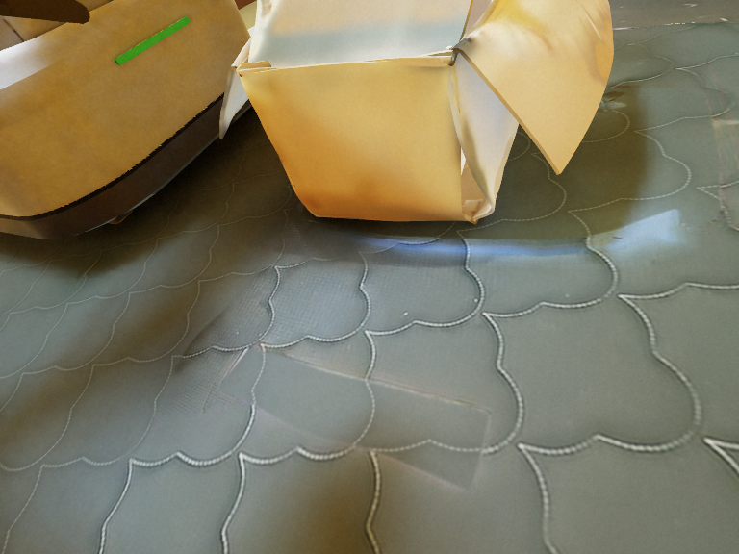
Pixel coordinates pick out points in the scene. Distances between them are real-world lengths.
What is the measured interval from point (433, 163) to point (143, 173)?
18.73 inches

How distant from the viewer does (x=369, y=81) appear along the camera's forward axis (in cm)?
31.2

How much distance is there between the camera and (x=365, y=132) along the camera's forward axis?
1.144 feet

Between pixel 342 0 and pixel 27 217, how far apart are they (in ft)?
1.869

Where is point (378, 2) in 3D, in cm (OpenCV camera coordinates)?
(0.8, -23.4, 31.3)

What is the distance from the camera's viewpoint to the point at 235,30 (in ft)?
2.271

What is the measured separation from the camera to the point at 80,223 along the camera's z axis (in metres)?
0.559

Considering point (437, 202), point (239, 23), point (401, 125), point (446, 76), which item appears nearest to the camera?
point (446, 76)

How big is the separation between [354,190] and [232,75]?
17.3 cm

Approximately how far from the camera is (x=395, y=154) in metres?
0.352

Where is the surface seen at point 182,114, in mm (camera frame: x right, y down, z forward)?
(-316, -273, 620)

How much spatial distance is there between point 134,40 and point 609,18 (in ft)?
2.067

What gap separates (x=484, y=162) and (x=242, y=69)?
25.5 centimetres

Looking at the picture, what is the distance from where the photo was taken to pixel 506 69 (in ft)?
0.926

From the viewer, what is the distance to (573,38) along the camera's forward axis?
319mm

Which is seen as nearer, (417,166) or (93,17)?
(417,166)

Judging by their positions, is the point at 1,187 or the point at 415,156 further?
the point at 1,187

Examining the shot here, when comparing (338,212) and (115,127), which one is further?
(115,127)

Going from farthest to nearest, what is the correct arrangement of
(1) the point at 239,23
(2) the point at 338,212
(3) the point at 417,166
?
(1) the point at 239,23, (2) the point at 338,212, (3) the point at 417,166

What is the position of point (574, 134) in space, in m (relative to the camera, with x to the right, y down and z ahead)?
(0.169, -0.118, 0.303)

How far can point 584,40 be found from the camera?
12.96 inches

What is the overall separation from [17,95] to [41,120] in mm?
33

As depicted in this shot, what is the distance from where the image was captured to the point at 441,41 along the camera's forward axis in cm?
28.1
